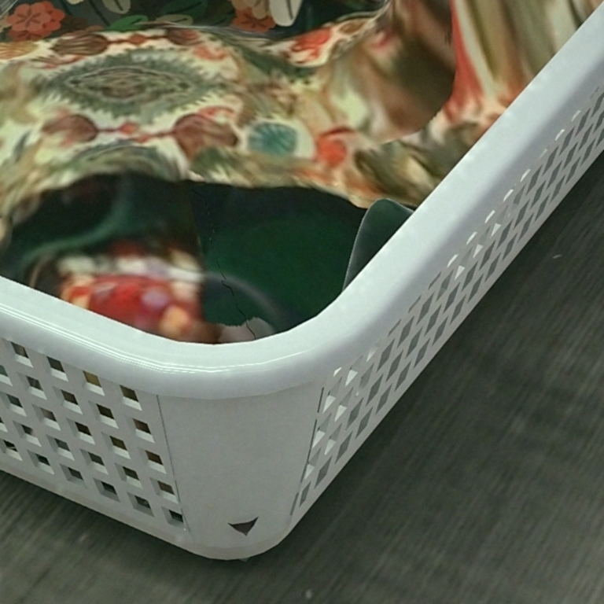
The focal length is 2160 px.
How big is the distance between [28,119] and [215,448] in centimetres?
14.0

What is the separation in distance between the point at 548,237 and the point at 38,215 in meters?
0.17

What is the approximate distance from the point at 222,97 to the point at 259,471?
0.13m

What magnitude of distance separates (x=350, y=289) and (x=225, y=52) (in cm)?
16.6

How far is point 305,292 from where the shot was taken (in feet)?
1.87

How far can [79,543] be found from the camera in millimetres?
569

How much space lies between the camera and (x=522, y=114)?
1.729ft

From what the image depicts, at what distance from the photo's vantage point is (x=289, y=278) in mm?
569

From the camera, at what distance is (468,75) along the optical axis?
0.61 meters

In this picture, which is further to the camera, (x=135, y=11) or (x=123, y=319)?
(x=135, y=11)

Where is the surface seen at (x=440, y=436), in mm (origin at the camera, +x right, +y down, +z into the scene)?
(38, 37, 595)

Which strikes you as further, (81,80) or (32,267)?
(81,80)

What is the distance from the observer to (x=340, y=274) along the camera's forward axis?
575mm

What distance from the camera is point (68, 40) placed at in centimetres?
63.1

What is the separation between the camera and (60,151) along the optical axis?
23.01 inches

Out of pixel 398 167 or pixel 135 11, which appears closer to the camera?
pixel 398 167

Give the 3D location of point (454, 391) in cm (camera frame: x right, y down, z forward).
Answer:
(4.3, 2.5, 60.9)
